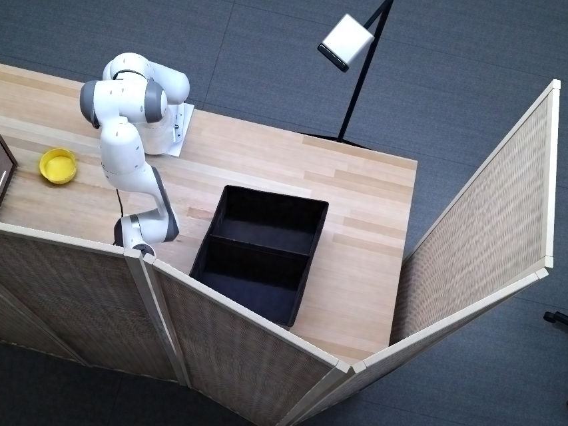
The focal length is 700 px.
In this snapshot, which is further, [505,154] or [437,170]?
[437,170]

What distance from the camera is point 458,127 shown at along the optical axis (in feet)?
11.28

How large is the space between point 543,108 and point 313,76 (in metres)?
2.11

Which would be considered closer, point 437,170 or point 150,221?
point 150,221

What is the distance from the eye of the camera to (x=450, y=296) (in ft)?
6.10

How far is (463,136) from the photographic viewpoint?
11.228 feet

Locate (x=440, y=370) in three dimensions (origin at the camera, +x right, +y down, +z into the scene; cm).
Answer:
(67.2, 67.6, 300.4)

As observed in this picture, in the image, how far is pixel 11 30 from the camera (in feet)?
11.18

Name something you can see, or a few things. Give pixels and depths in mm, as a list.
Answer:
- yellow bowl (60, 164): 2345 mm

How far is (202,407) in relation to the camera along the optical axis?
9.395 feet

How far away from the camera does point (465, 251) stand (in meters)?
1.80

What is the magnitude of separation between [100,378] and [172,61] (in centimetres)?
154.1

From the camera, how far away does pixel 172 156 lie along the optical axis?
2.39 metres

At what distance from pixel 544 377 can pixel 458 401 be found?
406 mm

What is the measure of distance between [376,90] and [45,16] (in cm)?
167.6

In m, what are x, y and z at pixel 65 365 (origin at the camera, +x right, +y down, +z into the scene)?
(-0.898, 0.626, 2.875)

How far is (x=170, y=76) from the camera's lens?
79.64 inches

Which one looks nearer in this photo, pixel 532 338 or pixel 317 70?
pixel 532 338
